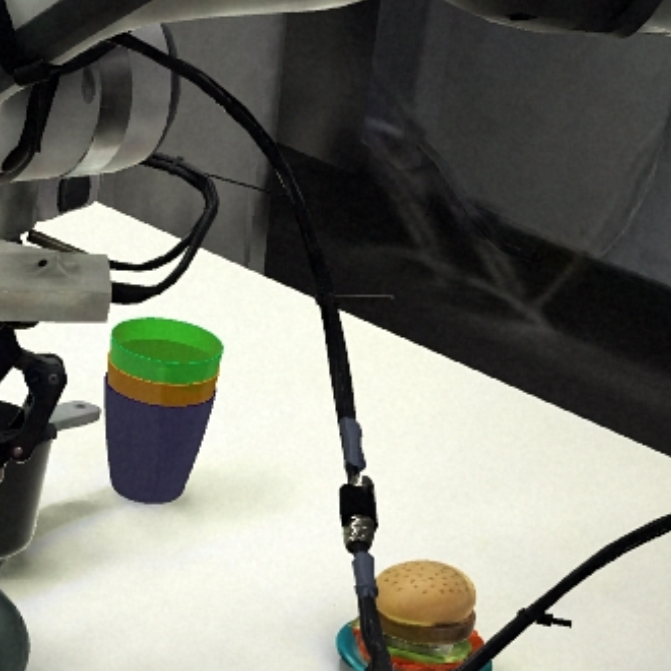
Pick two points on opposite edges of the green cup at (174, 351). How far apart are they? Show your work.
Physical size ≈ 7.6 cm
Edges: (110, 341), (221, 360)
Size in the image = √((221 - 110)² + (360 - 341)²) = 113 px
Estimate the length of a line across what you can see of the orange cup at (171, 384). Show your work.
Physical size ≈ 7.2 cm
Edges: (108, 375), (213, 390)
Size in the image = √((213 - 108)² + (390 - 375)²) = 106 px
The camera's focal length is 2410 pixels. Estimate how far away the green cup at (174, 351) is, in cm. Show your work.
Depth = focal length × physical size / size in the image = 2410 × 7.6 / 113 = 162.1 cm
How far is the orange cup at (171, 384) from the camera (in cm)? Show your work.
Depth = focal length × physical size / size in the image = 2410 × 7.2 / 106 = 163.7 cm
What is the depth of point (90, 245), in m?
2.125
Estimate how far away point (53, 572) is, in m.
1.563
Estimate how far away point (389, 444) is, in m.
1.819
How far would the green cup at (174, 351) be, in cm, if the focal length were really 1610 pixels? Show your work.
Depth = focal length × physical size / size in the image = 1610 × 7.6 / 113 = 108.3 cm
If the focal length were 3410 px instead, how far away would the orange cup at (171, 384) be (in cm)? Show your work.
Depth = focal length × physical size / size in the image = 3410 × 7.2 / 106 = 231.6 cm
